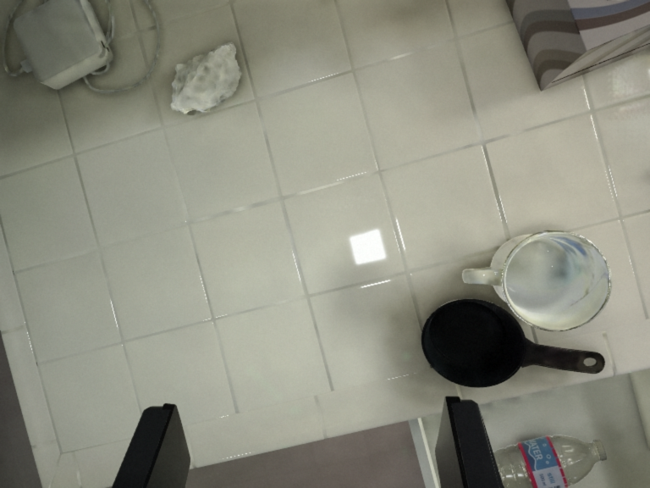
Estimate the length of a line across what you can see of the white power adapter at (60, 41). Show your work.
True size: about 10.0 cm
Opposite edges: (20, 62), (98, 22)
Size in pixels = sqrt((98 - 20)^2 + (62 - 22)^2) = 88 px
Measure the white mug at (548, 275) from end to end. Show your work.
True size: about 10.7 cm
Opposite edges: (502, 244), (601, 311)
Size in pixels = sqrt((601 - 502)^2 + (311 - 244)^2) = 120 px
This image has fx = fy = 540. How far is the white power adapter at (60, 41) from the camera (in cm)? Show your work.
Distance = focal length * true size / size in pixels = 540 * 10.0 / 88 = 61.4 cm
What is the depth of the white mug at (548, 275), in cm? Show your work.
Distance = focal length * true size / size in pixels = 540 * 10.7 / 120 = 48.1 cm
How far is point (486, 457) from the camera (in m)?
0.106
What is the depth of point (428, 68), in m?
0.566
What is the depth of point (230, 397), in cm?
60.6
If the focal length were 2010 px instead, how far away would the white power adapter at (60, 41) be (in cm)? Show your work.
Distance = focal length * true size / size in pixels = 2010 * 10.0 / 88 = 228.4 cm
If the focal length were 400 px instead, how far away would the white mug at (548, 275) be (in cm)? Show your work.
Distance = focal length * true size / size in pixels = 400 * 10.7 / 120 = 35.7 cm
